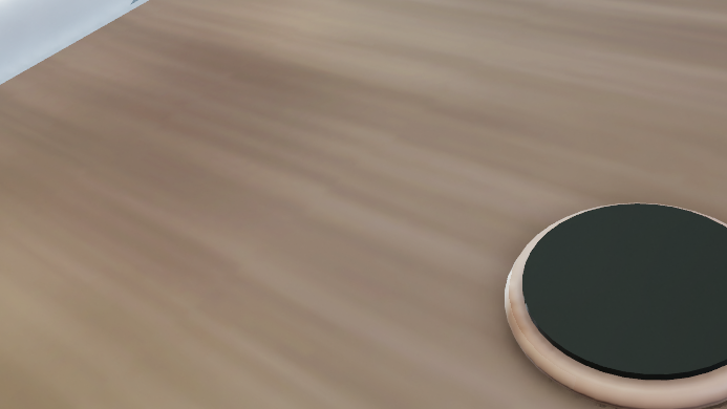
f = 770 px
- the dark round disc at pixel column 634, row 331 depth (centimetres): 12.7
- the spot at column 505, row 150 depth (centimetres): 18.1
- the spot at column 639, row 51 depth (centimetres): 20.2
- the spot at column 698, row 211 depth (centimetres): 15.4
